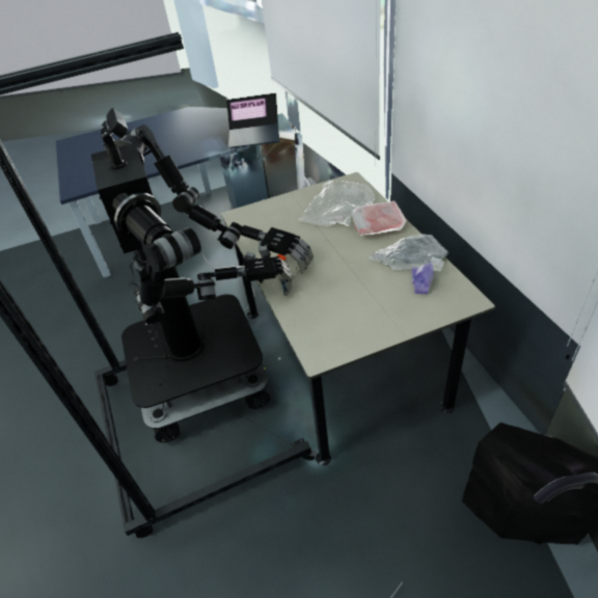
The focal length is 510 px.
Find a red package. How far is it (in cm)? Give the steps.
Location: (383, 218)
Edge pixels: (354, 222), (402, 214)
Span in pixels = √((402 - 354)² + (222 - 214)²) = 49 px
True span ≈ 23.0 cm
Distance from the camera = focal length × true span / span in pixels = 510 × 23.0 / 49 = 239.4 cm
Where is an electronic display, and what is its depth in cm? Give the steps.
Location: (253, 112)
Edge pixels: (228, 123), (278, 117)
Span in pixels = √((278 - 228)² + (123 - 117)²) = 50 px
True span ≈ 34.2 cm
Distance from the camera = focal length × true span / span in pixels = 510 × 34.2 / 50 = 348.8 cm
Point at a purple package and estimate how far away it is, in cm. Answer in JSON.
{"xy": [420, 275], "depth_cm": 212.0}
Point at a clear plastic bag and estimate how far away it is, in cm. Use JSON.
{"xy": [334, 207], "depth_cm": 253.7}
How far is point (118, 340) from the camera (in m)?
3.198
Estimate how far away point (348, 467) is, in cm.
242.5
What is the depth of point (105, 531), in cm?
233.2
